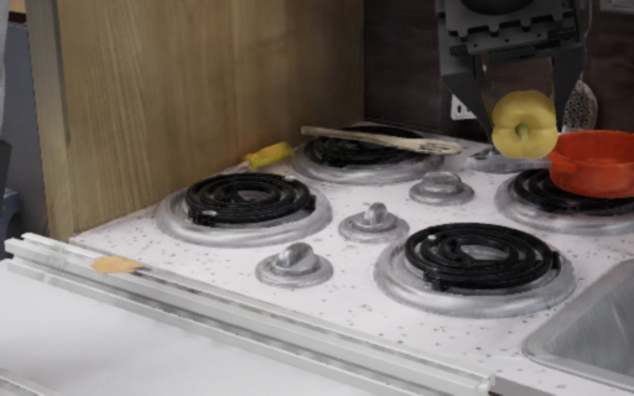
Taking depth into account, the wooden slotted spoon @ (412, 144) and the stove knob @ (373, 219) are 167 mm apart.
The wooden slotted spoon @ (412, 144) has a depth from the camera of 970 mm.
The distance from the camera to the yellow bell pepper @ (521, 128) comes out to 757 mm.
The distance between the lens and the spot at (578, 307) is 702 mm.
